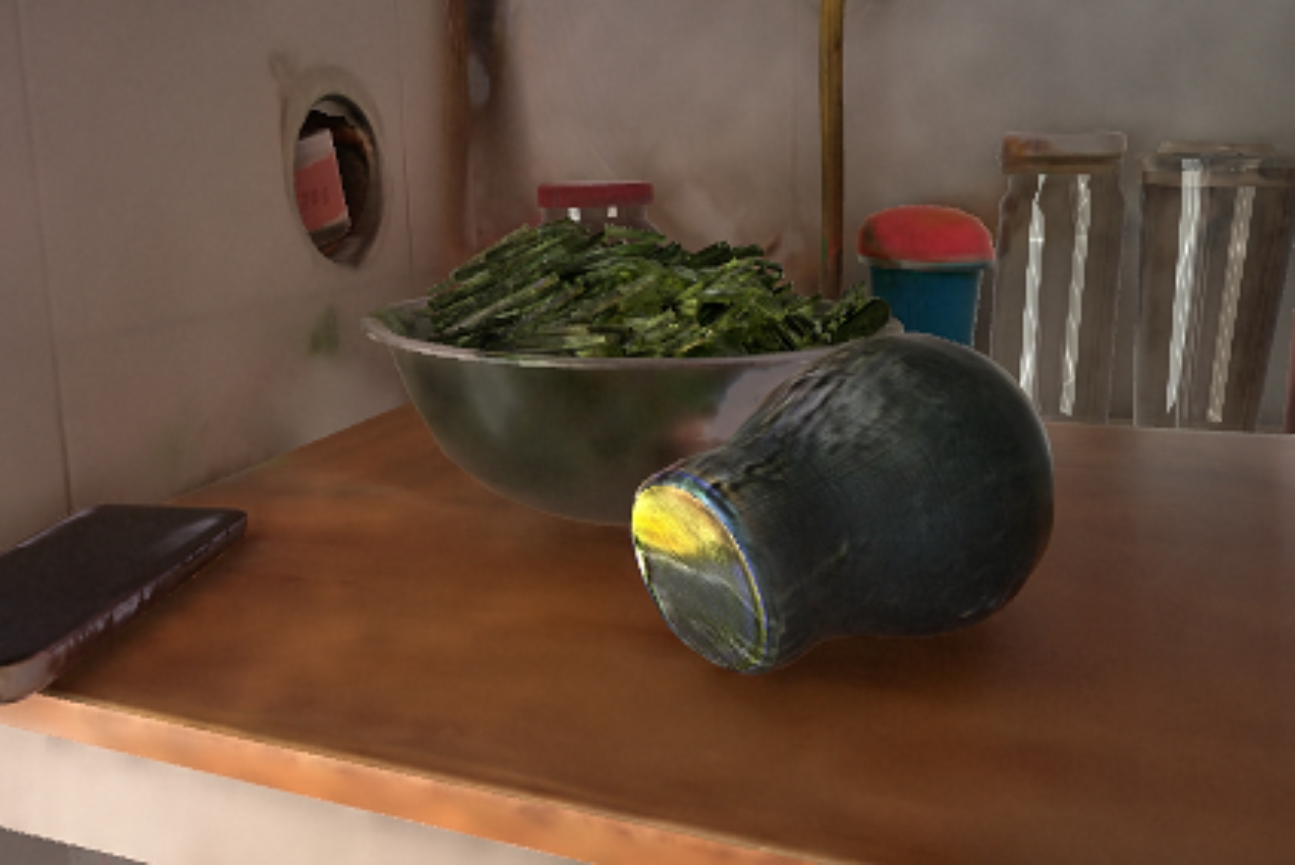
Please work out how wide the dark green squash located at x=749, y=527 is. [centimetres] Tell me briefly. Roughly 8.3cm.
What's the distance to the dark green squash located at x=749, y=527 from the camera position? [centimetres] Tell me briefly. Looks like 29.9cm.
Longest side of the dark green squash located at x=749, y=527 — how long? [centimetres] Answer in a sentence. It's 12.5cm long.
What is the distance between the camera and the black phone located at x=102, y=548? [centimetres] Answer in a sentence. It's 42.8cm away.
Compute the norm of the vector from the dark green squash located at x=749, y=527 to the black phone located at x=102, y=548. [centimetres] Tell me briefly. approx 25.6cm
